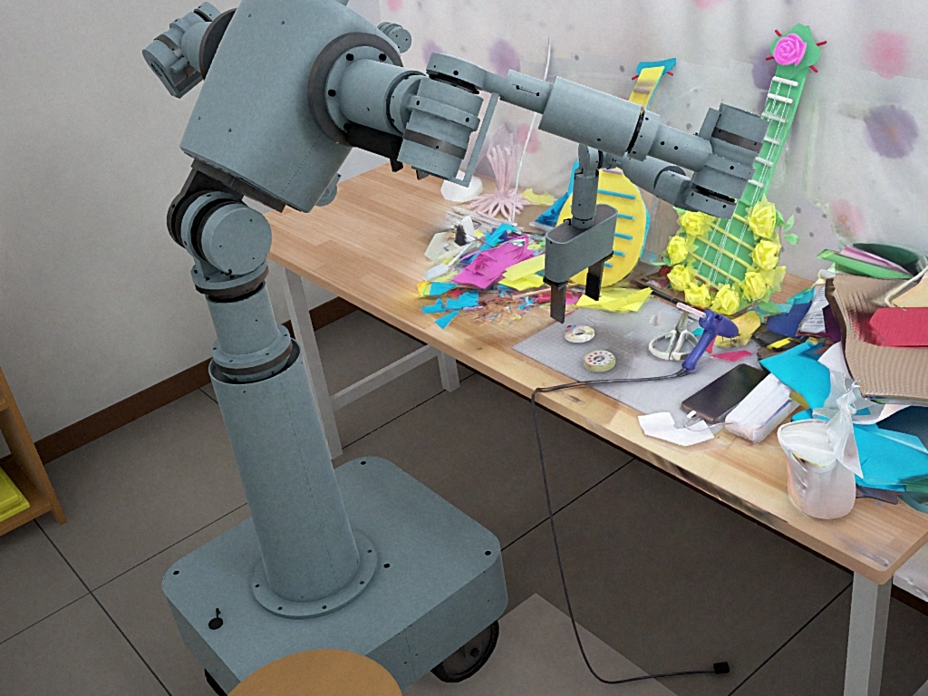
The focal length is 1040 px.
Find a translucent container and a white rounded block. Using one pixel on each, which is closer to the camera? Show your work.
Translucent container: pixel (823, 448), depth ≈ 141.0 cm
White rounded block: pixel (778, 405), depth ≈ 164.1 cm
Depths: 141.0 < 164.1
Answer: translucent container
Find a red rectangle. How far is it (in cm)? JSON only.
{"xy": [914, 327], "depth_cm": 160.7}
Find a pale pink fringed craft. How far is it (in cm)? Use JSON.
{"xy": [497, 146], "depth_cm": 247.5}
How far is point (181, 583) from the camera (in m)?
2.09
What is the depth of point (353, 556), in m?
2.02
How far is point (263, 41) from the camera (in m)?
1.59
